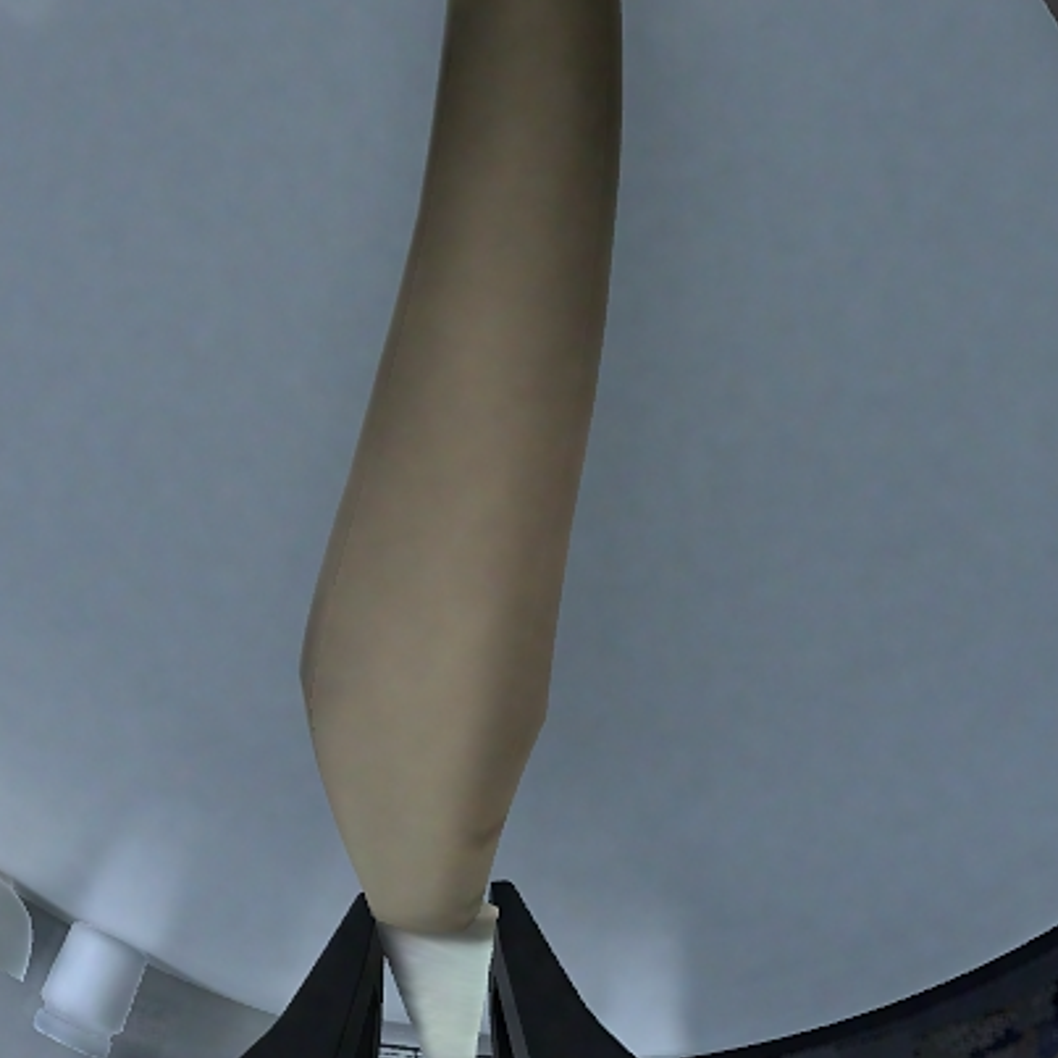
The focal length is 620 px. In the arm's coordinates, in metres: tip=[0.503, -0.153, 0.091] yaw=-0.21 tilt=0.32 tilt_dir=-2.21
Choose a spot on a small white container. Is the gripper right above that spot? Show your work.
Small white container: at (90, 991)
Where the gripper would land: (453, 794)
Offset right in the image: about -0.218 m
Offset up in the image: about -0.298 m
Image right, in the arm's axes = (cos(yaw), sin(yaw)) = (cos(-0.21), sin(-0.21)) = (0.978, -0.208)
Image up, in the arm's axes = (-sin(yaw), cos(yaw)) = (0.208, 0.978)
Move = offset right * image right + offset up * image up = -0.218 * (0.978, -0.208) + (-0.298) * (0.208, 0.978) = (-0.275, -0.246) m
Target = tip + move = (0.503, -0.153) + (-0.275, -0.246) = (0.228, -0.399) m
Length of the move = sqrt((-0.275)^2 + (-0.246)^2) = 0.369 m
Lined up (within 0.02 m)? 0.369 >= 0.02, so no
